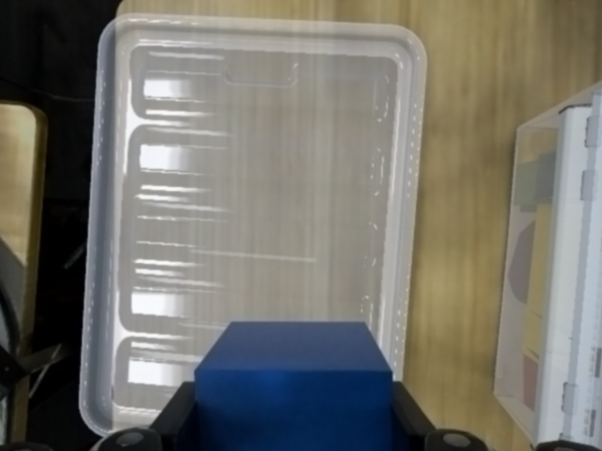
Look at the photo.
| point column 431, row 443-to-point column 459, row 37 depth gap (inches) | 8.5 |
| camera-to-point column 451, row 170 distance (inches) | 11.7 |
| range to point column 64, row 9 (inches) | 47.3 |
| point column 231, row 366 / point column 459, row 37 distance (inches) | 11.3 |
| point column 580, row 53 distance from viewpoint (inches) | 11.5 |
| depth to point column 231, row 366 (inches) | 4.3 |
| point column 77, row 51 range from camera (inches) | 47.4 |
